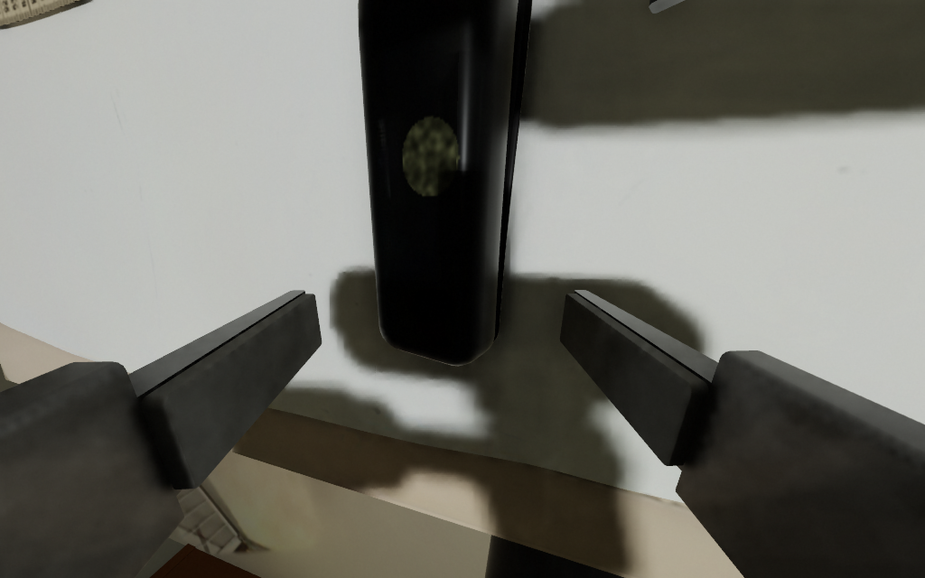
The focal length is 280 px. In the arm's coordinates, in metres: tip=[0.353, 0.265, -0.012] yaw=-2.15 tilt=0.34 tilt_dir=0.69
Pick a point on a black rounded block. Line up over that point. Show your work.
Black rounded block: pixel (434, 162)
Where the gripper would land: (452, 311)
Error right in the picture ~ -0.006 m
Error up in the picture ~ 0.049 m
Picture right, in the arm's axes = (cos(yaw), sin(yaw)) = (cos(-2.15), sin(-2.15)) = (-0.547, -0.837)
Picture up, in the arm's axes = (-sin(yaw), cos(yaw)) = (0.837, -0.547)
Move = error right * picture right + error up * picture up = -0.006 * (-0.547, -0.837) + 0.049 * (0.837, -0.547) = (0.044, -0.022) m
New position = tip + move = (0.353, 0.265) + (0.044, -0.022) = (0.397, 0.243) m
Length of the move = sqrt(0.044**2 + (-0.022)**2) = 0.049 m
Lined up before the move (within 0.02 m)? 0.049 >= 0.02, so no
